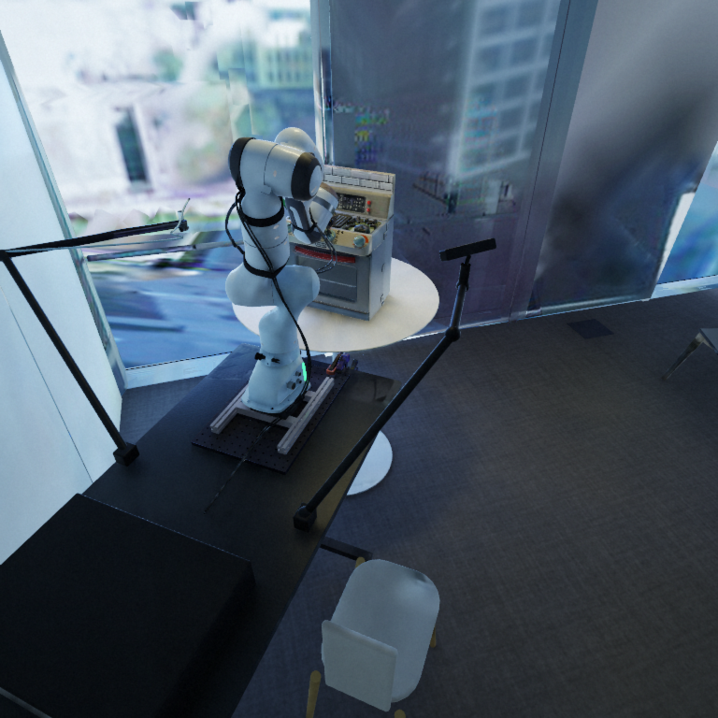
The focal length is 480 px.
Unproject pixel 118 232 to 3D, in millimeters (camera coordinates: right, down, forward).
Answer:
(-763, -401, 1529)

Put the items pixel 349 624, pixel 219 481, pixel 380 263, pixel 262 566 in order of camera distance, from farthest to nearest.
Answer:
pixel 380 263, pixel 349 624, pixel 219 481, pixel 262 566

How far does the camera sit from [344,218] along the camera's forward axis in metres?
1.885

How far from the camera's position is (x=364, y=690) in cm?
138.7

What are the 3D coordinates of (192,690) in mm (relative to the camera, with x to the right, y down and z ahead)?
(-304, 605, 881)

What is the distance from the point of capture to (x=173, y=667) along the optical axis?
0.840m

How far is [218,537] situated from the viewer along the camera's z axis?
3.760 ft

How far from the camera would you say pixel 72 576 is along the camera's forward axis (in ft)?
3.199

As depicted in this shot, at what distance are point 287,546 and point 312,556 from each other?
6.4cm

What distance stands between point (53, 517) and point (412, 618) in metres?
1.146

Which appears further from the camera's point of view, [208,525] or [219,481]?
[219,481]

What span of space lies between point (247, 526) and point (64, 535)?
15.38 inches

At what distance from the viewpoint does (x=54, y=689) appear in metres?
0.814

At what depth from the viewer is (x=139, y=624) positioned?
89.9cm

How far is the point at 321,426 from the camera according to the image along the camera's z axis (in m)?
1.444

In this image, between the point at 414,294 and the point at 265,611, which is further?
the point at 414,294

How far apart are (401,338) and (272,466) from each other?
2.604 feet
